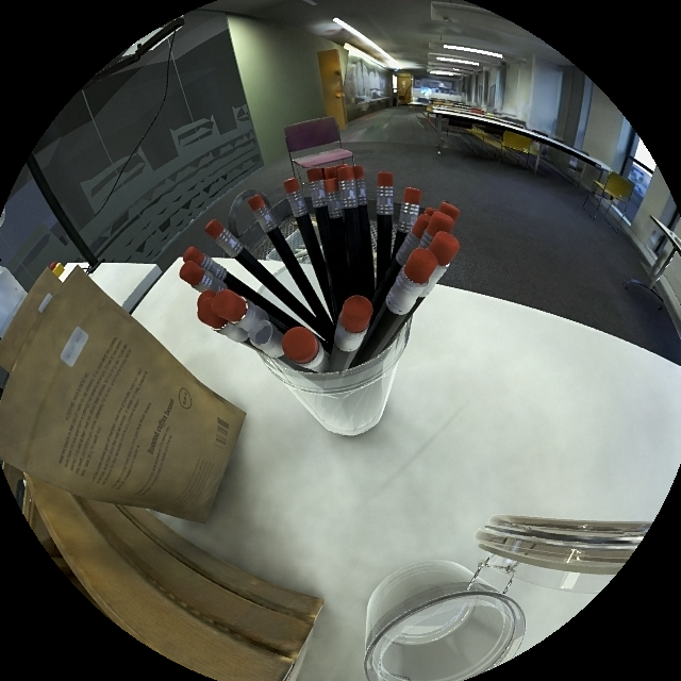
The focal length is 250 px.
how far away is the clear glass jar @ column 436, row 601 from the camera in this shot
In inches, please. Round it. Answer in JSON.

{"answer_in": 3}

how far away is the spot at column 212, row 468 from the camera in this shot
In inches, please. Round it. Answer in JSON.

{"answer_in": 7}

how far away is the black pencil @ column 286, row 298 from the camera in this shot
In inches, please. Round it. Answer in JSON.

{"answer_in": 5}

how far away is the spot at column 516, row 266 from the camera in this shot
In inches, please. Round it. Answer in JSON.

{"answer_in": 52}

how far away is the spot at column 316, row 553 from the camera in this shot
In inches, please. Round it. Answer in JSON.

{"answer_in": 6}

how far away is the spot at column 395, row 504 from the camera in this shot
In inches, please. Round it. Answer in JSON.

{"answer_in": 7}

What's nearer the camera in this picture, the spot at column 542, row 276 or the spot at column 541, row 421? Answer in JSON.

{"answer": "spot at column 541, row 421"}

The spot at column 482, row 245 is how far from the camera? In inches, please. Round it. Answer in JSON.

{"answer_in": 58}

